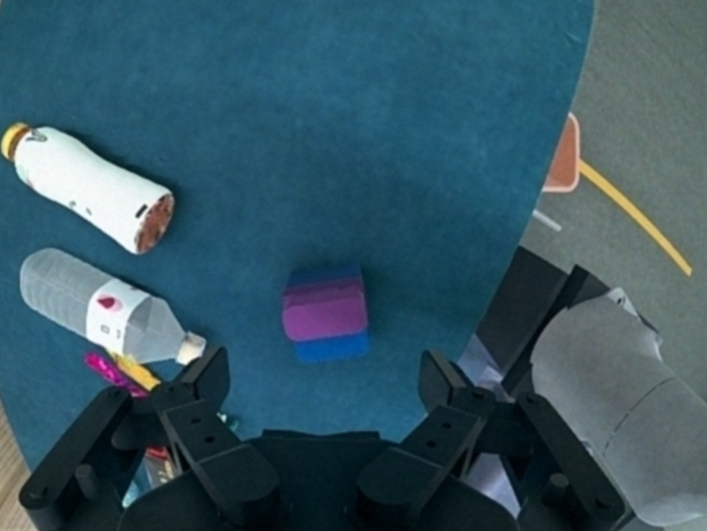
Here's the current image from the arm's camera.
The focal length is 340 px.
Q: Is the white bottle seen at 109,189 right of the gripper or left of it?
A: left
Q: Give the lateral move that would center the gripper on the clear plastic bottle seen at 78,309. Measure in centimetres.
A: left 24.1 centimetres
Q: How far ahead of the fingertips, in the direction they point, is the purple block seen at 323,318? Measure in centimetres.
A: 10.0 centimetres
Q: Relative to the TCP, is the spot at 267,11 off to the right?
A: no
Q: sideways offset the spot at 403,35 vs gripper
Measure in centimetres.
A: right 6.6 centimetres
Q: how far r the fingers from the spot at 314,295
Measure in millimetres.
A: 113 millimetres
